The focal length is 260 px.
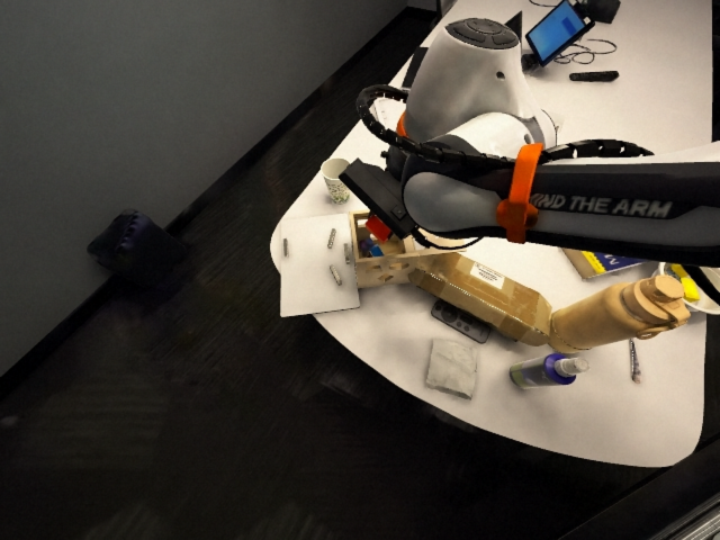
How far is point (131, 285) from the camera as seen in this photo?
1.577m

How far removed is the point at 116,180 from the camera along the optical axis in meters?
1.323

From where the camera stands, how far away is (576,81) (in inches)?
42.07

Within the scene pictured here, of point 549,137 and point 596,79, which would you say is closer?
point 549,137

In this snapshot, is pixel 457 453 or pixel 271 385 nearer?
pixel 457 453

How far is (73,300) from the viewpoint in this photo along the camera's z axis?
1.389 m

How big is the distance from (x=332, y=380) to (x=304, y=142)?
6.041ft

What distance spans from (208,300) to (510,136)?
5.471 ft

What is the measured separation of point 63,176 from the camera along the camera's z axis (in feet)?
3.768

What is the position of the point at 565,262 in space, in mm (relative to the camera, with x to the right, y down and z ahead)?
(553, -20, 693)

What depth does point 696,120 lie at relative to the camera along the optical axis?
934 mm

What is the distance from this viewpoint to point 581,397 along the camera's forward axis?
1.799 ft

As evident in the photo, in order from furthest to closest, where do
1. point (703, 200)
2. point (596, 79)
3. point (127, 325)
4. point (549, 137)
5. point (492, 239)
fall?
1. point (127, 325)
2. point (596, 79)
3. point (492, 239)
4. point (549, 137)
5. point (703, 200)

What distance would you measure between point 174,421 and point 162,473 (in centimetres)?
19.9

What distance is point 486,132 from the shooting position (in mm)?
230

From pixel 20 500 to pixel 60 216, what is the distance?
1253mm

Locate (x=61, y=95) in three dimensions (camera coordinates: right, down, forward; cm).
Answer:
(-120.9, -70.8, 104.2)

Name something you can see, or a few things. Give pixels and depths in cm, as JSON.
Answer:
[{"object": "tan water bottle lid", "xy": [649, 294], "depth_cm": 39.4}, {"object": "small whiteboard", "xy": [313, 287], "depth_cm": 67.7}, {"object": "brown cardboard package", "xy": [465, 282], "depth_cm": 59.4}, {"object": "tablet", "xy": [551, 36], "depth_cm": 101.9}, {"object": "white folded cloth", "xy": [450, 375], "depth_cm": 56.7}]
